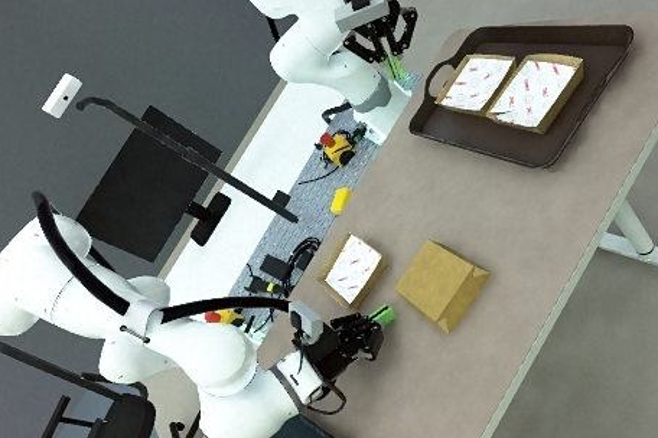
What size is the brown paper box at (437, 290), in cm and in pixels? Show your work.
Actual span ≈ 12.5 cm
Opposite edges: (420, 315), (461, 255)
Span in pixels = √((461 - 420)² + (315 - 255)²) = 73 px
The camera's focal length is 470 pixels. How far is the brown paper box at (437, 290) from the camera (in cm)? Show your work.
Depth = focal length × actual span / span in pixels = 470 × 12.5 / 73 = 80.5 cm
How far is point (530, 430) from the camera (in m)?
1.52
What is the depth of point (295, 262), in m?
1.41
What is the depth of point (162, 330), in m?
0.67
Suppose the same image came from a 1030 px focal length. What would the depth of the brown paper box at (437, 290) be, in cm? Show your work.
Depth = focal length × actual span / span in pixels = 1030 × 12.5 / 73 = 176.4 cm
